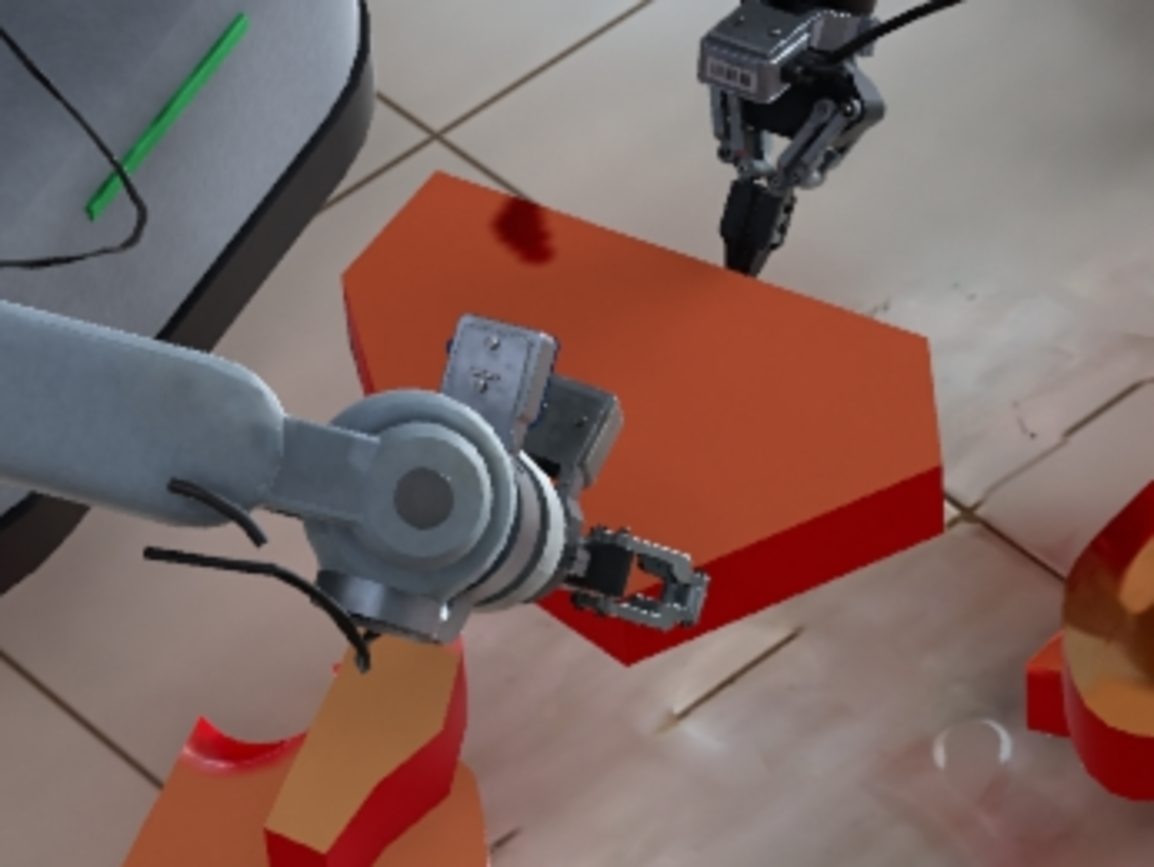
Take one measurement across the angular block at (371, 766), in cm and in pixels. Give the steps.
Actual size ≈ 7.5 cm
Edges: (307, 736), (442, 800)
Size in the image = √((442 − 307)² + (800 − 736)²) = 149 px
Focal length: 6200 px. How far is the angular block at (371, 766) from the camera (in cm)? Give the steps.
Distance from the camera = focal length × actual size ÷ size in the image = 6200 × 7.5 ÷ 149 = 312.1 cm
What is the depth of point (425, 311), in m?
3.11
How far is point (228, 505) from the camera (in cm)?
264.7
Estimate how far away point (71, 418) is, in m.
2.65
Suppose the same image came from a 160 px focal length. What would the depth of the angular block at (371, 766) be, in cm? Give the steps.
Distance from the camera = focal length × actual size ÷ size in the image = 160 × 7.5 ÷ 149 = 8.1 cm
